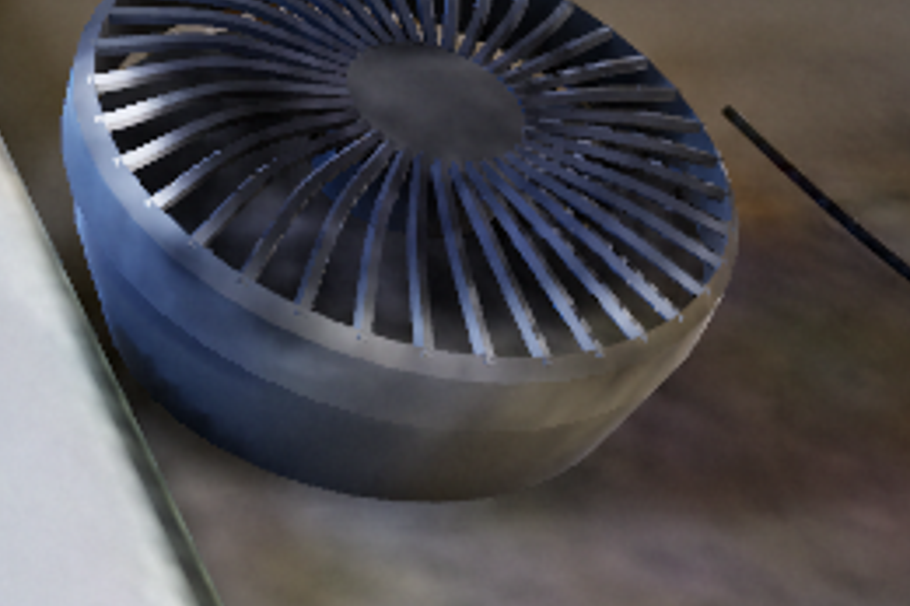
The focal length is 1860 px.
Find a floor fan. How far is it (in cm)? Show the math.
Location: (439, 324)
Edges: (74, 63), (678, 365)
Apparent size = √((678 - 74)² + (365 - 63)²) = 675 px
Real size ≈ 19.2 cm
Distance = focal length · real size / apparent size = 1860 · 19.2 / 675 = 52.9 cm
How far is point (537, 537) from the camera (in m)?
0.55
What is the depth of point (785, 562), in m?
0.57
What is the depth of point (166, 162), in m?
0.55
